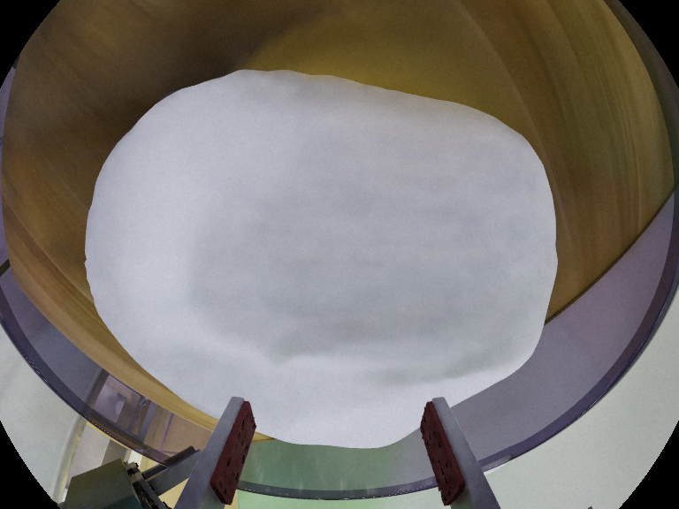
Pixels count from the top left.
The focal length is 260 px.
**Question:** Would the gripper have to move left or right to meet pixel (186, 357)?
**Answer:** Left.

**Question:** In this image, how far are the gripper's fingertips from pixel (431, 501), in m?
**Answer:** 0.327 metres.

**Question:** Under 0.03 metres from my fingertips to pixel (256, 384)? Answer yes or no.
**Answer:** No.

